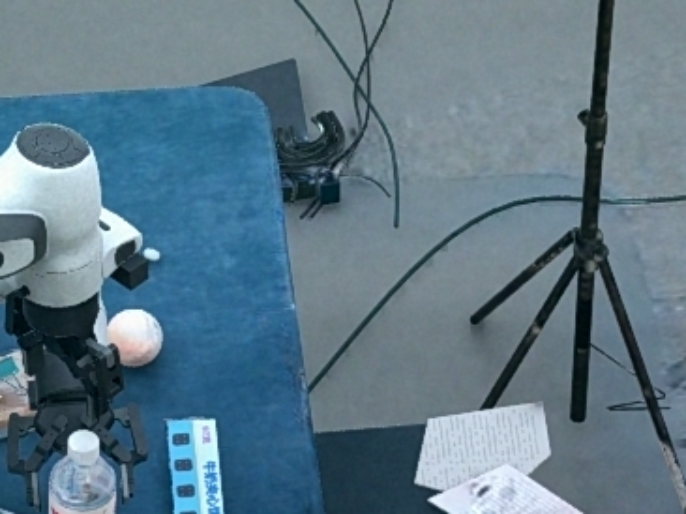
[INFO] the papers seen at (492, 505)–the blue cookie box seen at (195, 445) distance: 0.5m
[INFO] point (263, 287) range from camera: 4.3m
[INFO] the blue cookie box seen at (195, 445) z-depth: 4.1m
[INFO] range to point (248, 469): 4.1m
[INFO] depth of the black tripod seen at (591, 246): 4.9m
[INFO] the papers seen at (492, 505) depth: 4.4m
